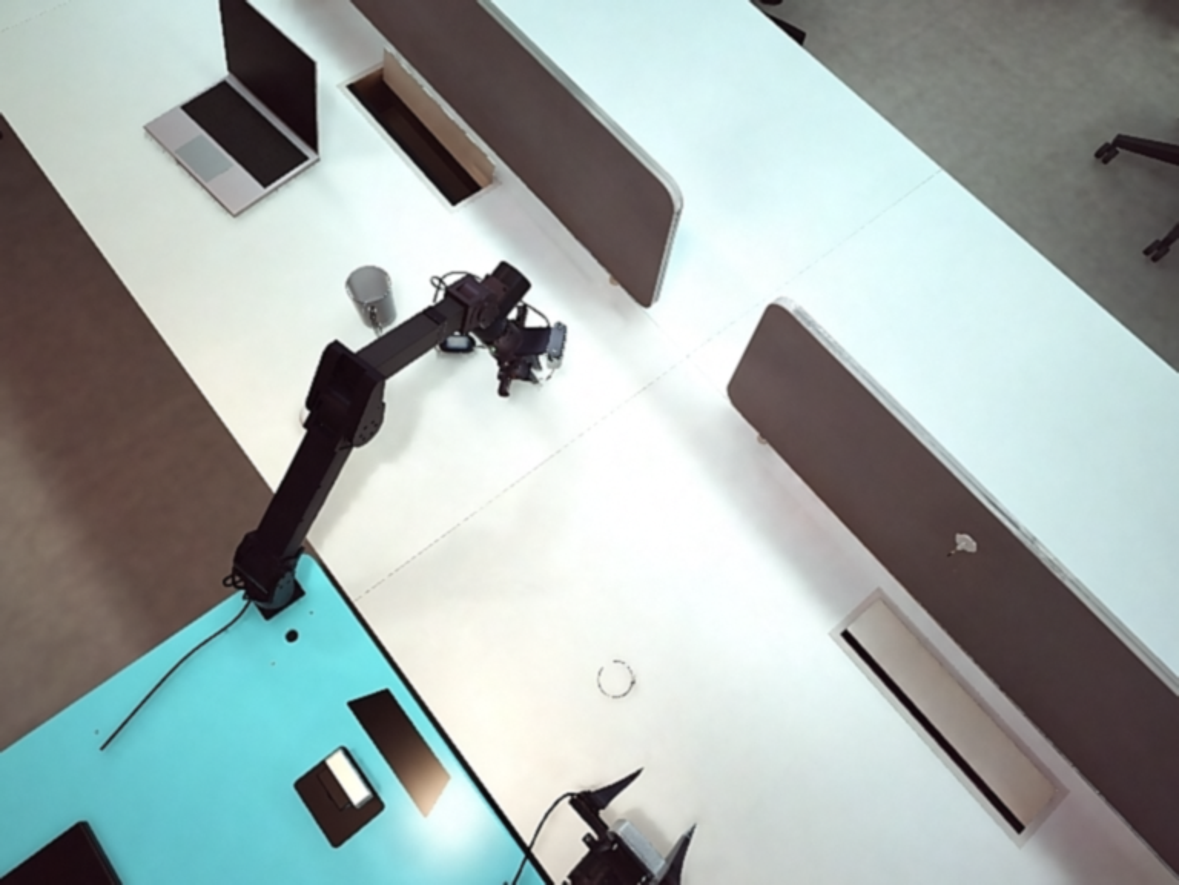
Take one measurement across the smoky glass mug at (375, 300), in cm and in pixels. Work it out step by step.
True span ≈ 11.1 cm
Edges: (359, 267), (388, 325)
Span in the image = √((388 − 359)² + (325 − 267)²) = 65 px
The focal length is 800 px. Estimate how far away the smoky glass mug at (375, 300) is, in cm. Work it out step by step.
Distance = focal length × true span / span in the image = 800 × 11.1 / 65 = 136.6 cm
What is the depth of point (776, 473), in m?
1.36
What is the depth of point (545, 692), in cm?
120.5
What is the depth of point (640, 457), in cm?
135.5
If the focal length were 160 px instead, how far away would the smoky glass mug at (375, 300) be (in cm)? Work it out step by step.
Distance = focal length × true span / span in the image = 160 × 11.1 / 65 = 27.3 cm
